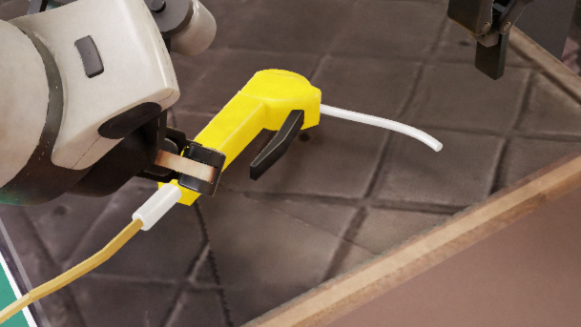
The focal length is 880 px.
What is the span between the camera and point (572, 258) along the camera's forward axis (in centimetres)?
60.5

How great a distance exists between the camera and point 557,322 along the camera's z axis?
0.567 meters

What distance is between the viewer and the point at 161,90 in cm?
41.4

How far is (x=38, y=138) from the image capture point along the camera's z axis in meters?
0.401

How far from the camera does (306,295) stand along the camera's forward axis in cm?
58.3

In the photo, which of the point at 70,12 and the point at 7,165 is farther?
the point at 70,12

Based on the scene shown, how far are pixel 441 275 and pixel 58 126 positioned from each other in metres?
0.294

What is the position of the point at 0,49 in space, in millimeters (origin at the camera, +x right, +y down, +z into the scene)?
(-128, -51, 386)

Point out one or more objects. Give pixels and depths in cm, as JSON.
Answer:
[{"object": "yellow air blow gun", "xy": [234, 126], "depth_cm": 65.6}]

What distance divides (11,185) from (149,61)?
8.7cm

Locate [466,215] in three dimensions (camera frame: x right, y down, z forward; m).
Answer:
(0.126, 0.038, 0.633)

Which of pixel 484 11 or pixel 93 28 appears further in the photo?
pixel 484 11

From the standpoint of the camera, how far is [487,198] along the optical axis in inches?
25.40

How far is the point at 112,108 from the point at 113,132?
0.055 ft

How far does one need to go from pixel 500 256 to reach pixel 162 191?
0.237 m

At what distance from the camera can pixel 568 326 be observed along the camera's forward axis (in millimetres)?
565

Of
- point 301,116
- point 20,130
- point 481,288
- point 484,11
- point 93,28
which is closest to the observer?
point 20,130

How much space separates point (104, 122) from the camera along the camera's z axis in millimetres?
416
